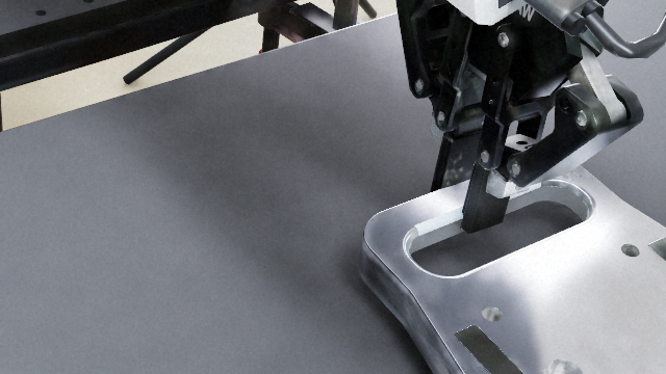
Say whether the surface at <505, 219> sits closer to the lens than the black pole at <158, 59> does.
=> yes
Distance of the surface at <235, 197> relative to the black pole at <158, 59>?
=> about 135.0 cm
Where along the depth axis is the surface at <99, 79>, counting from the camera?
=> about 193.0 cm
